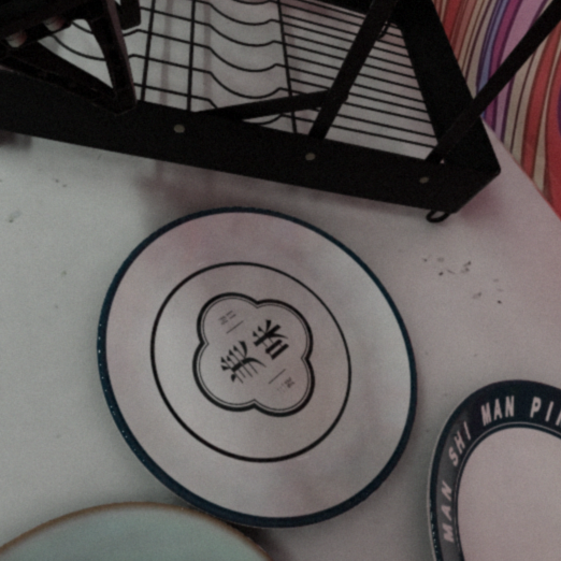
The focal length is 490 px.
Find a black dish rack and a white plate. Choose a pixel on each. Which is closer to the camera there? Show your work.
Black dish rack: pixel (363, 175), depth ≈ 37.0 cm
White plate: pixel (193, 353), depth ≈ 29.6 cm
Comparison: 29.6 < 37.0
Closer to the camera: white plate
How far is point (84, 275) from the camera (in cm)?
30.9
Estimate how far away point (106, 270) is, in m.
0.32
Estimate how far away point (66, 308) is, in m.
0.29
